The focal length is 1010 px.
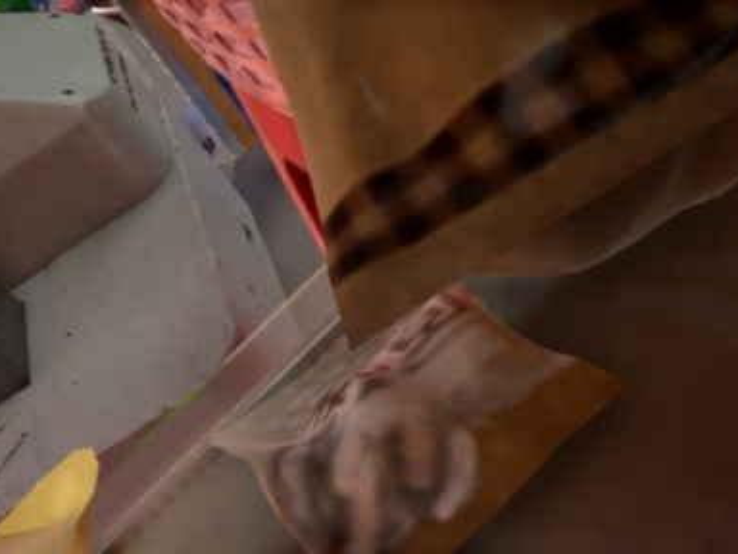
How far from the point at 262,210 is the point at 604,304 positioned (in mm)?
1141

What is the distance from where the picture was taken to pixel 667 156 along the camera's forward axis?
15.2 cm

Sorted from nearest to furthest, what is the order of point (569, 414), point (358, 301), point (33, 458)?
point (358, 301)
point (569, 414)
point (33, 458)

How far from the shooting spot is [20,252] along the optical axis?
95.5 centimetres

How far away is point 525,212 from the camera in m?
0.14

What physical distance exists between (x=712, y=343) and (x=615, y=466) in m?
0.03

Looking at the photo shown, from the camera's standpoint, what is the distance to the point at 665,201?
16.9cm

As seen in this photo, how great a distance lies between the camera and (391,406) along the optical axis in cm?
16.6

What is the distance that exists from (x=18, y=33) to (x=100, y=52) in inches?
3.54

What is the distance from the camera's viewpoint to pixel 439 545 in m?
0.15

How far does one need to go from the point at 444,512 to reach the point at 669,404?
4.8 centimetres

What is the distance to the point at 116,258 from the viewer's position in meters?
0.92

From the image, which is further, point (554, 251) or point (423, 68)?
point (554, 251)

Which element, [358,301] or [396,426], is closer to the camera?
[358,301]

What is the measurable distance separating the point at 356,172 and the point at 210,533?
0.10m

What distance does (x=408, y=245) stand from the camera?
0.14 m

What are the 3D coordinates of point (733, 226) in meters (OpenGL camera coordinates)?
(0.071, 0.010, -0.196)

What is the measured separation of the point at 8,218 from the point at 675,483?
0.86 metres

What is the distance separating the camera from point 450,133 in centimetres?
14.5

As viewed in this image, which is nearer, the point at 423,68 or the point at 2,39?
the point at 423,68

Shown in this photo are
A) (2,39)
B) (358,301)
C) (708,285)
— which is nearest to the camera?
(358,301)

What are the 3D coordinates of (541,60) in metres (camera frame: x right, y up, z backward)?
(0.024, 0.030, -0.141)

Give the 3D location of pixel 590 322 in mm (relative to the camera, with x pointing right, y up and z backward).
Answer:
(44, -9, -197)
